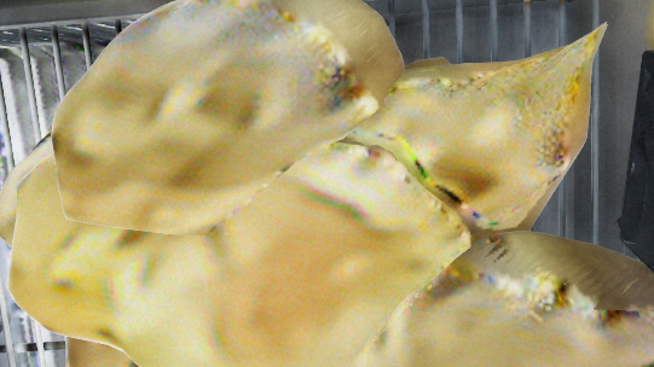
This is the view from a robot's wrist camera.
The remaining forward travel before the fingers are even with the pointed golden food seen at (476, 140) is 0.09 m.
The surface at (165, 343) lies at roughly 0.19 m from the camera.
The lateral move that lines the hand up with the pointed golden food seen at (476, 140) is 0.05 m right.
To bring the tool in line with the surface at (609, 274), nudge it right.
The lateral and vertical move bringing the gripper in line with the surface at (165, 343) is 0.03 m left and 0.08 m down.
